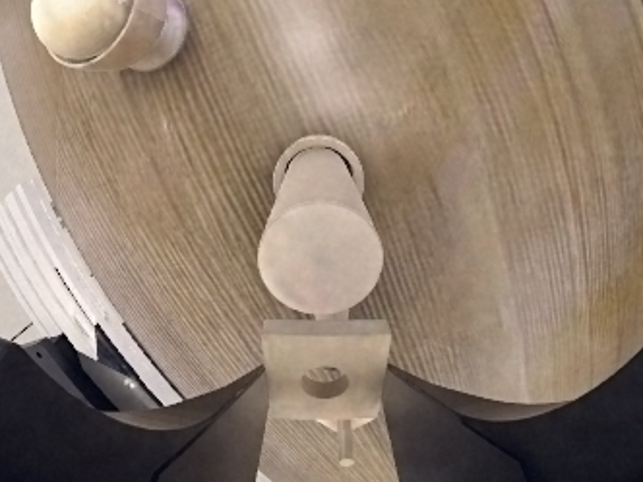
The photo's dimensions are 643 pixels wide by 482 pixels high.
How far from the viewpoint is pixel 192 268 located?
0.18 m

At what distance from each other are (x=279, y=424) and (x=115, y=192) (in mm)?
191

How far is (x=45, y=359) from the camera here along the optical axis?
192mm

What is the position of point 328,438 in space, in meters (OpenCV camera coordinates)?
(0.006, 0.152, 0.236)

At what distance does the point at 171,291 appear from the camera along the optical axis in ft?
0.61

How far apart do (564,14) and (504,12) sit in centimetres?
4.3

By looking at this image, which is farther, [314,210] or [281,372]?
[281,372]

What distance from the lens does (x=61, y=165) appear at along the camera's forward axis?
157mm

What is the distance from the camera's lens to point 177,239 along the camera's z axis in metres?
0.17

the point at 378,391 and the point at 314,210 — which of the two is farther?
the point at 378,391

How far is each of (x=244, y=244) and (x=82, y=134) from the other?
0.364 ft

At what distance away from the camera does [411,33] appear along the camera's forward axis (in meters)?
0.14

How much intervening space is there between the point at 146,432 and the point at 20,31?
0.774 feet

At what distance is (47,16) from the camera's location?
0.215ft

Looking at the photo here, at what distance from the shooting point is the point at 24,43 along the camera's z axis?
0.418 feet

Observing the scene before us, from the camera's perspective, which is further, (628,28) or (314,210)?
(628,28)

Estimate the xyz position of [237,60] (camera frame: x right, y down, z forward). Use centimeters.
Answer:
(-3.9, -8.2, 14.0)

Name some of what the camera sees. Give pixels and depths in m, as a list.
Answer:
- wooden ring [322,142]: 0.140 m
- larger wooden block [297,393]: 0.120 m
- wooden egg cup [153,26]: 0.099 m
- thick wooden cylinder [318,239]: 0.075 m
